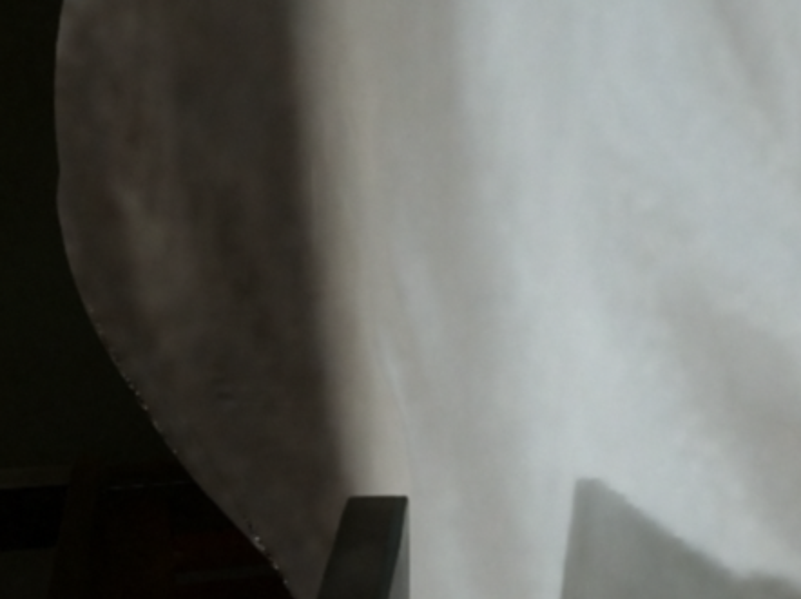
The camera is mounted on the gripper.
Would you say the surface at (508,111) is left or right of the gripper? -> left
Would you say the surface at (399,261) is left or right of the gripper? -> left
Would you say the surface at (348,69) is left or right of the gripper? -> left
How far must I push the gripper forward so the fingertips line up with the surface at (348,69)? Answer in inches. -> 3
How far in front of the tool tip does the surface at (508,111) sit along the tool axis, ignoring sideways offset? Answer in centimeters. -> 3
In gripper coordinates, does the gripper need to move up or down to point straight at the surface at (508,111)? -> up
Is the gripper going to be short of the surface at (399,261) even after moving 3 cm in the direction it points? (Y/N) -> Y
